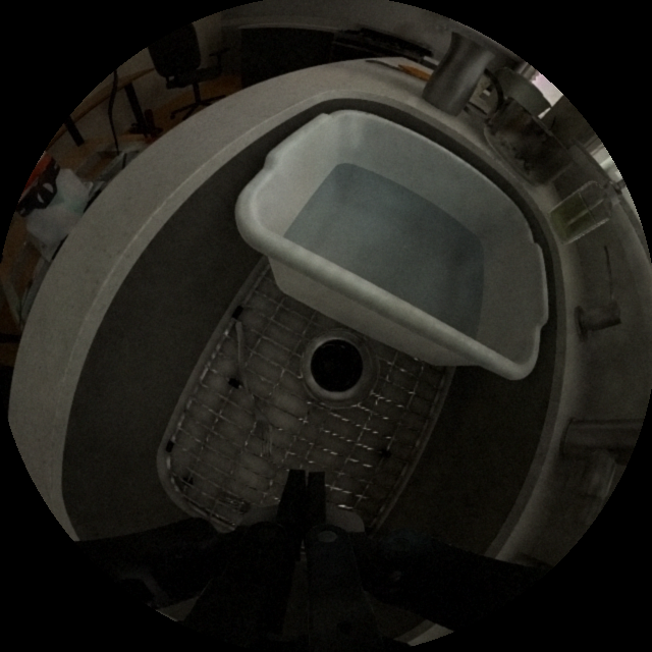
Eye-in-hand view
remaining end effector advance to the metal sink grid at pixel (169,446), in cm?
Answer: 17.7
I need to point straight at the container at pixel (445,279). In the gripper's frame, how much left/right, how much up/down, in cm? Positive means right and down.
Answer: [18.7, -15.5]
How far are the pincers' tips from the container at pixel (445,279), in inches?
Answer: 12.6
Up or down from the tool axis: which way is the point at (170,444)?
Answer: down
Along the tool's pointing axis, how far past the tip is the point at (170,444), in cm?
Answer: 17.8
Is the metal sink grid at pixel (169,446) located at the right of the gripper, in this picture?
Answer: no
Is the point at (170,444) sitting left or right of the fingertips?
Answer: left
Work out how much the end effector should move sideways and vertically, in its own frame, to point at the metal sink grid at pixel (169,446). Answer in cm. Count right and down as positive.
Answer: [-22.9, 10.0]
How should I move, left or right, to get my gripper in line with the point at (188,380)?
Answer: left
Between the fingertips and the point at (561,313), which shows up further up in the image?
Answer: the point at (561,313)
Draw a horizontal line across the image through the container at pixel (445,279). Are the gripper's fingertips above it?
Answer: no
